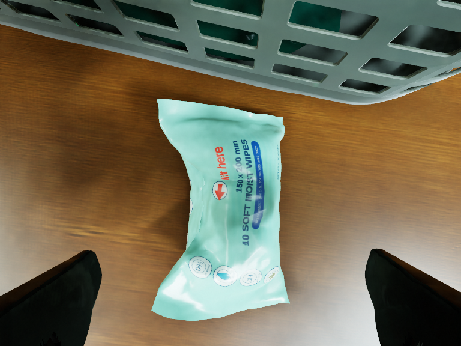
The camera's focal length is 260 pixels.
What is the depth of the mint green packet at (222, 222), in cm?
15.1
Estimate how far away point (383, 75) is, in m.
0.114
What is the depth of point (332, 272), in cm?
17.4
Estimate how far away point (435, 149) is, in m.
0.182
